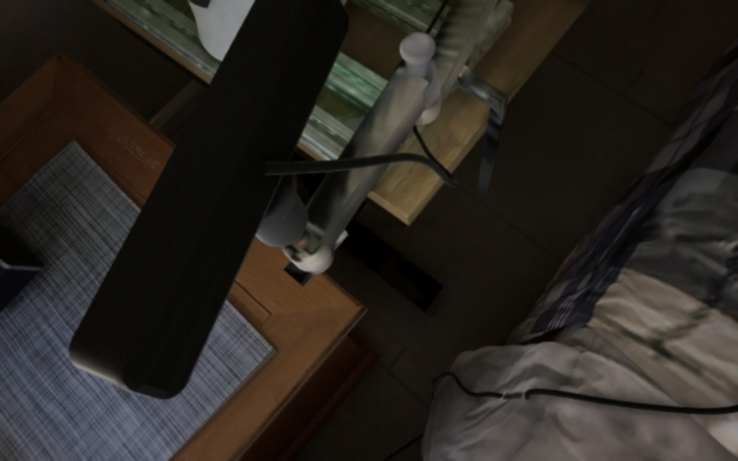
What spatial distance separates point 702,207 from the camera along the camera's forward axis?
655mm

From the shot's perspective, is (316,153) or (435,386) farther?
(435,386)

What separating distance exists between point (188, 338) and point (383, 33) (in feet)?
1.94

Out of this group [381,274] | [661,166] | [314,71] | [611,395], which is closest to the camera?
[314,71]

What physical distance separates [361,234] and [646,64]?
0.88 meters

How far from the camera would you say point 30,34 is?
111.0cm

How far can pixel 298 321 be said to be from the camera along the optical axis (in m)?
0.70

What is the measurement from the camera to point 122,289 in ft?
0.61

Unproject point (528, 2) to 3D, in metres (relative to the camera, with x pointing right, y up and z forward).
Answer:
(0.198, 0.283, 0.687)

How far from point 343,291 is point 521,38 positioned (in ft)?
1.25

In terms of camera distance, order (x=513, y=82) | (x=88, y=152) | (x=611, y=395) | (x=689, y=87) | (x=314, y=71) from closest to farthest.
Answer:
1. (x=314, y=71)
2. (x=611, y=395)
3. (x=513, y=82)
4. (x=88, y=152)
5. (x=689, y=87)

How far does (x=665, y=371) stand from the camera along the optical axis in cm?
59.4

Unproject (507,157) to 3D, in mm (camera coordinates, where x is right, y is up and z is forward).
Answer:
(351, 183, 1397)

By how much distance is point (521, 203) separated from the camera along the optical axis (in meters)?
1.35

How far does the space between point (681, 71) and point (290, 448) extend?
1.32m

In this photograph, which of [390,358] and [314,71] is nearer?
[314,71]

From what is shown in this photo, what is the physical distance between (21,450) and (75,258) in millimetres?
246

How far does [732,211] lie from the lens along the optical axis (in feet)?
2.09

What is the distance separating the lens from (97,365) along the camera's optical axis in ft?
0.58

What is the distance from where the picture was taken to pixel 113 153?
807 millimetres

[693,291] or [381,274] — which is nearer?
[693,291]

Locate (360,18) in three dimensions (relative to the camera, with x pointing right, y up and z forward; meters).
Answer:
(-0.010, 0.272, 0.711)

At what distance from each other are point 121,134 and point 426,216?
2.492 feet
